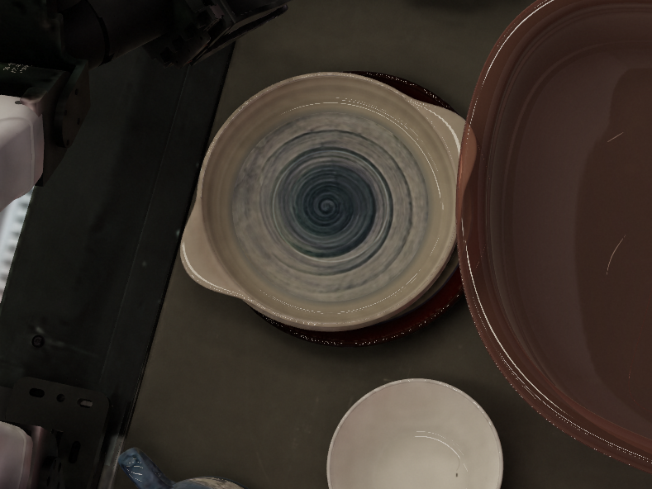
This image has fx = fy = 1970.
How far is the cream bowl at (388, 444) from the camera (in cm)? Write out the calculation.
True size ≈ 11.7 cm
Edges: (328, 453), (502, 453)
Size in pixels = 502 − 328 = 174 px
Depth = focal length × true size ÷ size in pixels = 1970 × 11.7 ÷ 174 = 132.5 cm
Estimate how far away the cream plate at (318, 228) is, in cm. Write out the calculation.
True size ≈ 19.0 cm
Edges: (295, 327), (364, 76)
Size in pixels = √((364 − 295)² + (327 − 76)²) = 260 px
Depth = focal length × true size ÷ size in pixels = 1970 × 19.0 ÷ 260 = 144.0 cm
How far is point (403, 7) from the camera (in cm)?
146.2
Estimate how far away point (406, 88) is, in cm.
142.2
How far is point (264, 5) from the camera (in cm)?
131.2
